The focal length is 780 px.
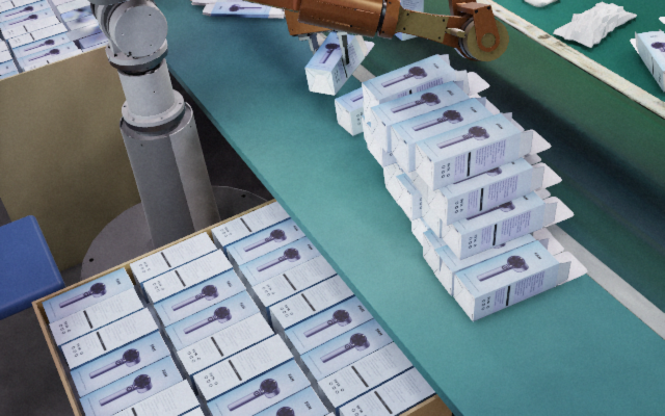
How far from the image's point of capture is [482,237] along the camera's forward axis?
4.106 feet

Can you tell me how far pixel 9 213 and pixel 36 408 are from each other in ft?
1.849

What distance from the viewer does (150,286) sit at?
4.701 feet

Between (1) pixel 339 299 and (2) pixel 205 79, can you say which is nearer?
(1) pixel 339 299

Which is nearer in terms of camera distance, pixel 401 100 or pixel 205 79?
pixel 401 100

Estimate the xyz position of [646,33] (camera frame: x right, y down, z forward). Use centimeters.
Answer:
(71.0, -39.3, 175.4)

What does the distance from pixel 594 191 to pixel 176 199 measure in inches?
35.50

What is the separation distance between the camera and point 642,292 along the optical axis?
1.276 metres

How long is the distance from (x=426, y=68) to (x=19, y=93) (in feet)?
3.960

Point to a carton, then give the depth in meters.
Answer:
[537, 210], 1.269 meters

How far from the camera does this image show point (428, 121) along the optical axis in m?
1.266

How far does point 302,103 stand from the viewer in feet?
5.677

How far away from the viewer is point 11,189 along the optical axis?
7.239 ft

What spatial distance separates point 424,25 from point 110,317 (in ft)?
2.448

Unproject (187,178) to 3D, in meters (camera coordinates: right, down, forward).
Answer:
(-0.326, -0.067, 1.748)

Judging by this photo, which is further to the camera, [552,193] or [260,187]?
[260,187]

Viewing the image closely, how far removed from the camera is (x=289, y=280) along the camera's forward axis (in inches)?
55.91

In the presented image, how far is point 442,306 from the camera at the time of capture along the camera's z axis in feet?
4.166
